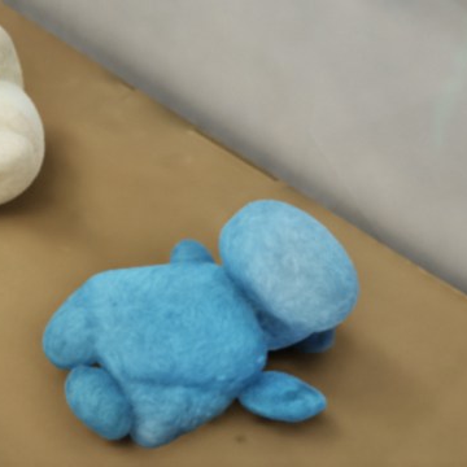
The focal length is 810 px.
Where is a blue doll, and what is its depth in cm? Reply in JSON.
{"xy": [200, 310], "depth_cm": 17.1}
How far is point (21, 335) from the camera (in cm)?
19.0
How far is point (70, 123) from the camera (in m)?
0.254
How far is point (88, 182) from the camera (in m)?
0.234
